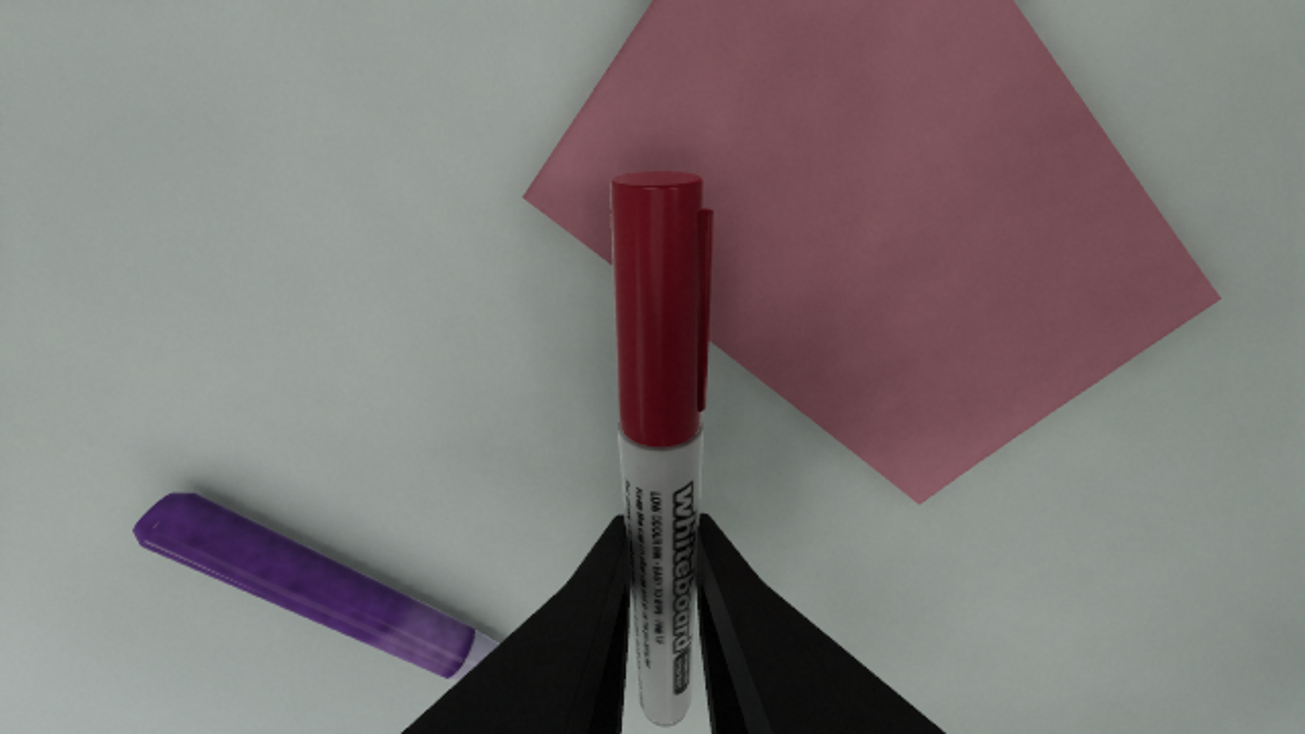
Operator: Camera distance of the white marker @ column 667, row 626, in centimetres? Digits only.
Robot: 11.1
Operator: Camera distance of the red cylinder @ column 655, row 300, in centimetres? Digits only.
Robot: 7.1
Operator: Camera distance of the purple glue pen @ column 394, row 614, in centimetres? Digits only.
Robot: 14.0
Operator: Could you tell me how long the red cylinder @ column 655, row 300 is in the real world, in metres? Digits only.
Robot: 0.045
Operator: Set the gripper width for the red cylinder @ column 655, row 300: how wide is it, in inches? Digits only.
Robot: 0.6
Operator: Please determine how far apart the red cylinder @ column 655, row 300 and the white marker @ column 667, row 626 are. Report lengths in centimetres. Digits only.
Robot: 8.1
